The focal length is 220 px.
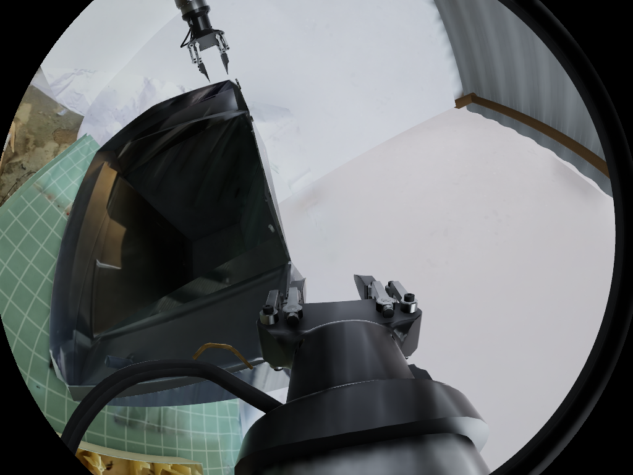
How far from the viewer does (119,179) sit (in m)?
0.492

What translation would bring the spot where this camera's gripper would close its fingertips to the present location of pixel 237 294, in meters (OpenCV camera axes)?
(-0.125, 0.036, 0.062)

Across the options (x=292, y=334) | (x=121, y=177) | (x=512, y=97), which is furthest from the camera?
(x=512, y=97)

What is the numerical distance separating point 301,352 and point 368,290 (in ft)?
0.311

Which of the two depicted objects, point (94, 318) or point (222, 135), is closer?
point (94, 318)

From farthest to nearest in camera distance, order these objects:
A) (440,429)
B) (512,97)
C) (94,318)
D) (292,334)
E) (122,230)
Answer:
1. (512,97)
2. (122,230)
3. (94,318)
4. (292,334)
5. (440,429)

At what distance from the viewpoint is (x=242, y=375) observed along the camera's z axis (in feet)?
0.574

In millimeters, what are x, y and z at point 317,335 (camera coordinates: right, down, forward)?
(0, 38, 82)

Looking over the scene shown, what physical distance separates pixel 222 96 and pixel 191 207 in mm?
374

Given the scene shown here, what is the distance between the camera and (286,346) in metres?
0.098

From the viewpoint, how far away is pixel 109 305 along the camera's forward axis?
0.352 m

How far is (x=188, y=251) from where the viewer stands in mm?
725

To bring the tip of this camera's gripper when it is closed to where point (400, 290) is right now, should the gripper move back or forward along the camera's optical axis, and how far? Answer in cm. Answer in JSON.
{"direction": "back", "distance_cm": 10.2}

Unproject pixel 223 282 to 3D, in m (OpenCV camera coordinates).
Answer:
(-0.184, 0.088, 0.411)

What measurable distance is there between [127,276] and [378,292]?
2.026ft

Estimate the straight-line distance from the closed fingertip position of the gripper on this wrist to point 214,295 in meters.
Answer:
0.182

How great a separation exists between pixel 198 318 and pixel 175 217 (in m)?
0.548

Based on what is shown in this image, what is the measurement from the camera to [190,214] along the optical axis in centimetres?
68.5

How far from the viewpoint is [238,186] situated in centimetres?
68.1

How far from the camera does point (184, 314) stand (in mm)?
284

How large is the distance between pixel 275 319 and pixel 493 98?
67.08 inches

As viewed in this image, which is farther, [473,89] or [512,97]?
[473,89]

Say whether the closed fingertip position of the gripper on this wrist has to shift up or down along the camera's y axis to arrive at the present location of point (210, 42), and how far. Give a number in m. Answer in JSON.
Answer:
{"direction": "up", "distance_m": 0.495}

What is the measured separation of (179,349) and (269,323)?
0.221 meters

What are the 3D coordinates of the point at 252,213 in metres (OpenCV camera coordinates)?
(-0.199, -0.076, 0.674)

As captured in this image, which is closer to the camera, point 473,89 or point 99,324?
point 99,324

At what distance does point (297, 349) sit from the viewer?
3.55 inches
